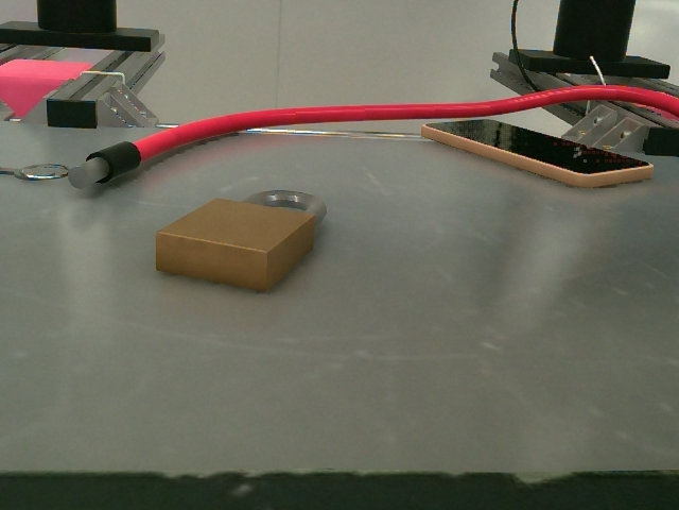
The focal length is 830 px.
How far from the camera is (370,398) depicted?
239 millimetres

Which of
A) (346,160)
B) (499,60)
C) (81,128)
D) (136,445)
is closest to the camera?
(136,445)

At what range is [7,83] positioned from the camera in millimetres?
622

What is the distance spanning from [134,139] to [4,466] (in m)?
0.345

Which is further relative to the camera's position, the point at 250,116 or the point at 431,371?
the point at 250,116

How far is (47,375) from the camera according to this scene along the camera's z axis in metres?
0.238

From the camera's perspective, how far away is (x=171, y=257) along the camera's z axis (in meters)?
0.312

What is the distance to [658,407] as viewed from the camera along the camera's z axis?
246 millimetres

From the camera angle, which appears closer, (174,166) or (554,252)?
(554,252)

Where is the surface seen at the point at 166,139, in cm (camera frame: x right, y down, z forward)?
(-9.9, -6.6, 47.5)

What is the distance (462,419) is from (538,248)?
16.1 centimetres

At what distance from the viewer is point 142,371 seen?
24.5 cm

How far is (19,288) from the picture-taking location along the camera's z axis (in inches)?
11.57

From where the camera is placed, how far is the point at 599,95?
65.5cm

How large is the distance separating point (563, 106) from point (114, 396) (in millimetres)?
577

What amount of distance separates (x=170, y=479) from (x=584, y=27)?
0.720 metres

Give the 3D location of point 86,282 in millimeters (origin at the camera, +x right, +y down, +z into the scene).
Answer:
(-93, 10, 303)
